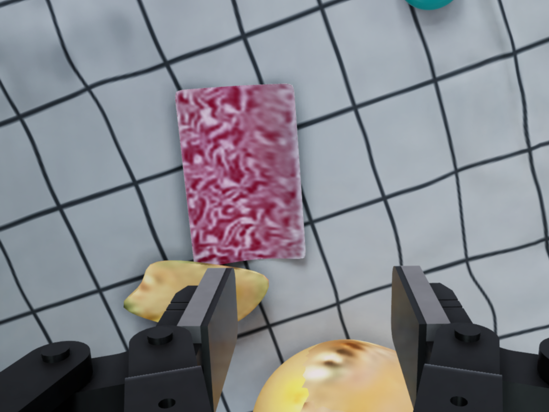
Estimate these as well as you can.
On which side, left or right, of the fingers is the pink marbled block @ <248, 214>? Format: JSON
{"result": "left"}
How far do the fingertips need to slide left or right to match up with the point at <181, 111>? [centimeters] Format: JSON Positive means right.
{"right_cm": -6.1}
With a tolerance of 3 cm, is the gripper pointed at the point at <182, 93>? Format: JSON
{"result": false}
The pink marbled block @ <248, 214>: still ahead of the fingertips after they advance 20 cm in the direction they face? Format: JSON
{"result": false}
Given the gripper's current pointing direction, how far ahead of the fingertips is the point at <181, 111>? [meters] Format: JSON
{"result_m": 0.122}
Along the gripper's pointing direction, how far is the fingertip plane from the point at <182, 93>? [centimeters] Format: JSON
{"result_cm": 12.3}
